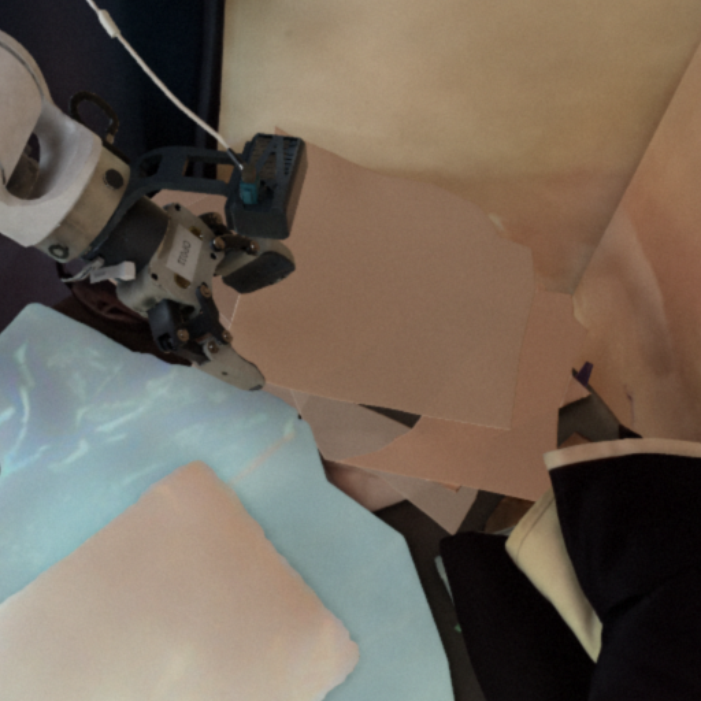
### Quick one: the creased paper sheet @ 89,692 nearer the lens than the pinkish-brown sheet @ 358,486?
yes

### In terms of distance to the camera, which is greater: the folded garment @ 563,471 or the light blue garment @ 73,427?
the light blue garment

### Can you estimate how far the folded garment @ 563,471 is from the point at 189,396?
0.344 metres

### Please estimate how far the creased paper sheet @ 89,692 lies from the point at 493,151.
0.710 metres

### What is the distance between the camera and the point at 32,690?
0.651 metres

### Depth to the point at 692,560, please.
0.605 metres

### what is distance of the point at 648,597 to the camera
0.600 metres

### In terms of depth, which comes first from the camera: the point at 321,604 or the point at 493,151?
the point at 321,604

